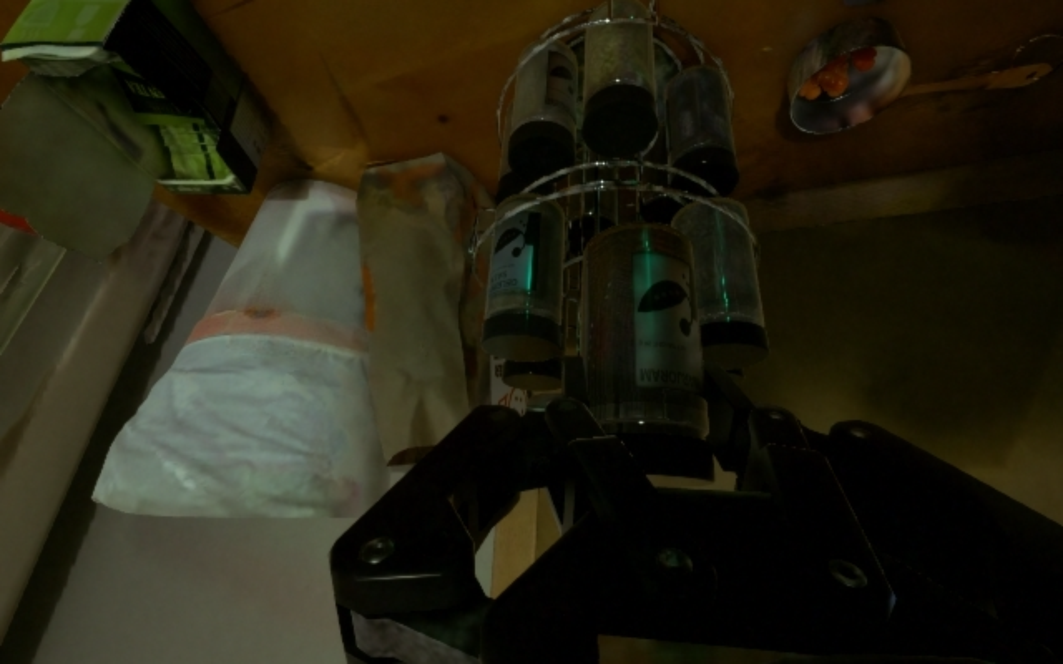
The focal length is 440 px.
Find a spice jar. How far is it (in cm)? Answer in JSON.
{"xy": [608, 70], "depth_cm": 25.7}
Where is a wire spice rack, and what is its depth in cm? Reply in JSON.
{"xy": [578, 45], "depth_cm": 31.8}
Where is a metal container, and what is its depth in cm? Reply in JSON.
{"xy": [847, 39], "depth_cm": 28.9}
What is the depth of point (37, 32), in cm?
26.2
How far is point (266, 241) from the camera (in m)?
0.439
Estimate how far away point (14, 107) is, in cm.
27.0
